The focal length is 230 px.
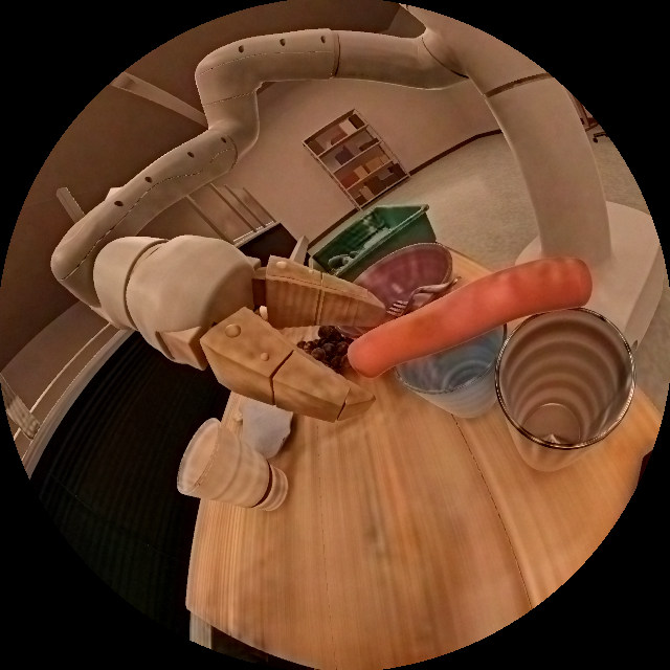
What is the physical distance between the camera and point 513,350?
9.3 centimetres

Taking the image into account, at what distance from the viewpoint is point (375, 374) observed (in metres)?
0.15

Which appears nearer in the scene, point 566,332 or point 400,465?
point 566,332

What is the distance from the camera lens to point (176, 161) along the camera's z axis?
18.5cm

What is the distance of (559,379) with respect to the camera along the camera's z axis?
0.10m

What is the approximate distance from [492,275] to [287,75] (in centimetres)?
45.5

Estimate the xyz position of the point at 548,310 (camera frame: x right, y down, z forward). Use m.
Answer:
(0.095, -0.011, 0.073)

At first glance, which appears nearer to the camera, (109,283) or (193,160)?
(109,283)

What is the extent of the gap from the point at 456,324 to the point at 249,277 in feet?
0.45

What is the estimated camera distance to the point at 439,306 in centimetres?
11.0

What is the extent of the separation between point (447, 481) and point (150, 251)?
10.85 inches

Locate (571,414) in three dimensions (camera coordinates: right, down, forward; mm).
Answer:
(164, 55, 95)

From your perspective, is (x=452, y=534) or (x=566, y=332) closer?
(x=566, y=332)

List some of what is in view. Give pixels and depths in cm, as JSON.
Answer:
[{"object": "fork", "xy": [447, 286], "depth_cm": 16.3}, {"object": "brown striped cup", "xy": [579, 381], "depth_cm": 8.4}, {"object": "whitish cup", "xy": [208, 474], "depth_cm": 15.8}]

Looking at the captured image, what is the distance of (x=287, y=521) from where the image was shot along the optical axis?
191mm

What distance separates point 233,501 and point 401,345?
8.78 inches

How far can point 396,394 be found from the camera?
0.758ft

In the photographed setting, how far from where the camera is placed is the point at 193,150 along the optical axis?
0.20 m
